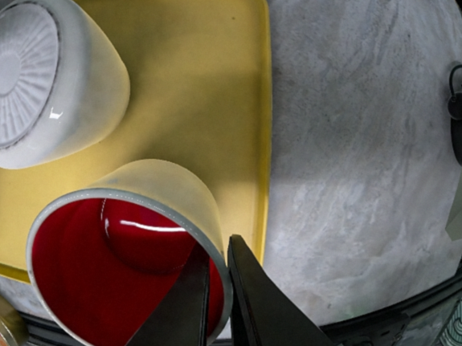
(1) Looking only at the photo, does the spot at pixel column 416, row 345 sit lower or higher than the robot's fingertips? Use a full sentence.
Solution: In the photo, the spot at pixel column 416, row 345 appears lower than the robot's fingertips.
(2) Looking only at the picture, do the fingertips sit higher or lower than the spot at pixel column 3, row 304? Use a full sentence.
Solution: The fingertips are higher in the picture.
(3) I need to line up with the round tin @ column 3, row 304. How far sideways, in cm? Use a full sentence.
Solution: Lining my fingers up with the round tin @ column 3, row 304 takes a sideways move of 25.7 centimetres to the left.
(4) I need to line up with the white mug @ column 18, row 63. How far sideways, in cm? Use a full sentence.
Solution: Lining my fingers up with the white mug @ column 18, row 63 takes a sideways move of 9.2 centimetres to the left.
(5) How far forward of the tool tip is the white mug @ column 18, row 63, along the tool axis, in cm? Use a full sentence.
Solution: The approach-axis offset between the TCP and the white mug @ column 18, row 63 is 2.4 centimetres.
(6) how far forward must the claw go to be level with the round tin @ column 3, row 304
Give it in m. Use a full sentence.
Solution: Counting only the direction the gripper points, the round tin @ column 3, row 304 is ahead of the jaw tips by 0.006 metres.
